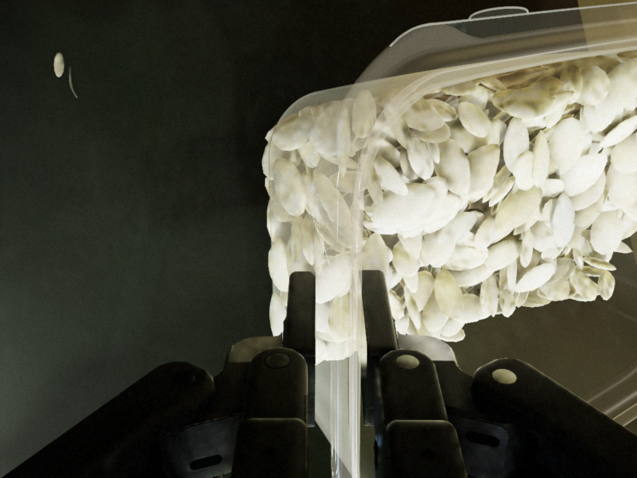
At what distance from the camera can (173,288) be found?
250 millimetres

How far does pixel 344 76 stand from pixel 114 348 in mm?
132

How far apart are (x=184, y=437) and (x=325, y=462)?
8.96 inches

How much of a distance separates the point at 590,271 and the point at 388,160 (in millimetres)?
124

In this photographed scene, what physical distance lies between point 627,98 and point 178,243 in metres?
0.155

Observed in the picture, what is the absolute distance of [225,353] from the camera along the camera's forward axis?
277 millimetres

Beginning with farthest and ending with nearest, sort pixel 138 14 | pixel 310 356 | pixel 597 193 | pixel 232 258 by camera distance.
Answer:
pixel 232 258 → pixel 597 193 → pixel 138 14 → pixel 310 356

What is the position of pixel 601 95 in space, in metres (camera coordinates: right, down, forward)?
(0.085, -0.043, 0.205)

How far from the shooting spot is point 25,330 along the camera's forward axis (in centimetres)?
22.1

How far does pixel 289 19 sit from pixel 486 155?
0.291 ft

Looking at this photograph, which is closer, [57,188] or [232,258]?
[57,188]

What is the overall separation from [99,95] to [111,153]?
1.9 cm

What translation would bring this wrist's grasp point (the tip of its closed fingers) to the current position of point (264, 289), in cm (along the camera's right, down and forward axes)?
(-2.7, 0.3, 9.2)

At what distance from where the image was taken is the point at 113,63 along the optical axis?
0.206 metres

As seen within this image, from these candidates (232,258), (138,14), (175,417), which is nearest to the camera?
(175,417)

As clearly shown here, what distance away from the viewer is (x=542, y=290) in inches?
10.62

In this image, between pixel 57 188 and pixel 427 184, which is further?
pixel 57 188

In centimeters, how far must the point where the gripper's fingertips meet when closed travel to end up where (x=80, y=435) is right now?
8.2

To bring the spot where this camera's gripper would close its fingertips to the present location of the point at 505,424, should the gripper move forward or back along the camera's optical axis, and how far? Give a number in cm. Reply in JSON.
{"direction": "back", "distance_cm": 5.4}

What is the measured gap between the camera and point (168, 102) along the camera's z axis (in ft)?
0.727

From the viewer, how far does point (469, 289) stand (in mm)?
253

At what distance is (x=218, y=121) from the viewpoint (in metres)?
0.236

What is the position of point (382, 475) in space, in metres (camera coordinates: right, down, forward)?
(0.012, 0.044, 0.126)

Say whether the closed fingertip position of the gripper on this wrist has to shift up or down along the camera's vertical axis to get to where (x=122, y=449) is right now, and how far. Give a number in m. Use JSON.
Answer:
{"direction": "down", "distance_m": 0.019}

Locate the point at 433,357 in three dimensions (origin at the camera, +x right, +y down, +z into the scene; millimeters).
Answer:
(25, 26, 149)

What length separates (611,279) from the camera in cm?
24.8

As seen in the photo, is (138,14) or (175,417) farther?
(138,14)
